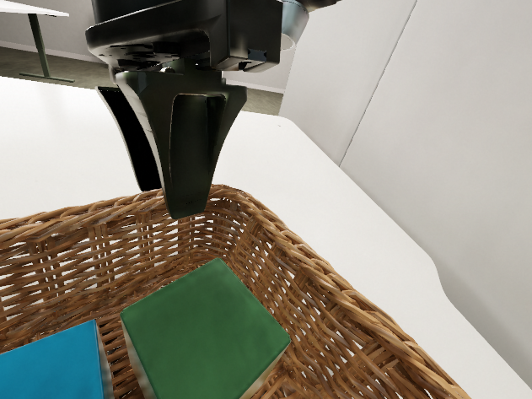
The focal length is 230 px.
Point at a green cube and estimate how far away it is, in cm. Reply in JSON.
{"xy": [177, 369], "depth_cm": 7.8}
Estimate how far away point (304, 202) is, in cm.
30.0
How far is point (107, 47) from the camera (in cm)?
10.6
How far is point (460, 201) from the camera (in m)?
0.26
